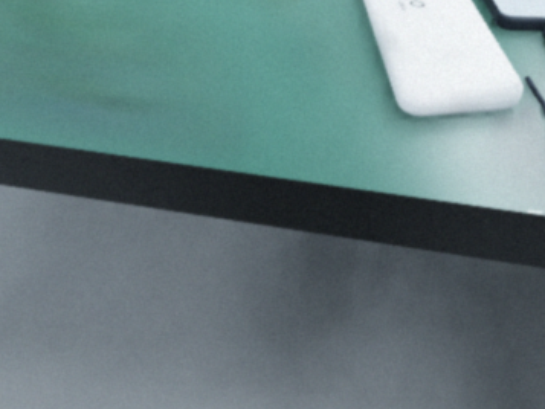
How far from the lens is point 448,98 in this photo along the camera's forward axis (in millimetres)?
249

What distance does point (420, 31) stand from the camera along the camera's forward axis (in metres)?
0.289

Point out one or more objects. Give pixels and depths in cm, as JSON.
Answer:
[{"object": "white power bank", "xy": [431, 22], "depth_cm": 29.5}]

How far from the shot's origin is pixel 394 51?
10.90 inches

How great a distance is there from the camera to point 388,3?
0.312m

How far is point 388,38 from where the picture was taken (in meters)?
0.286

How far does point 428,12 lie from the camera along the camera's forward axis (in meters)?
0.302

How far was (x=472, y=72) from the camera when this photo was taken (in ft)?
0.848
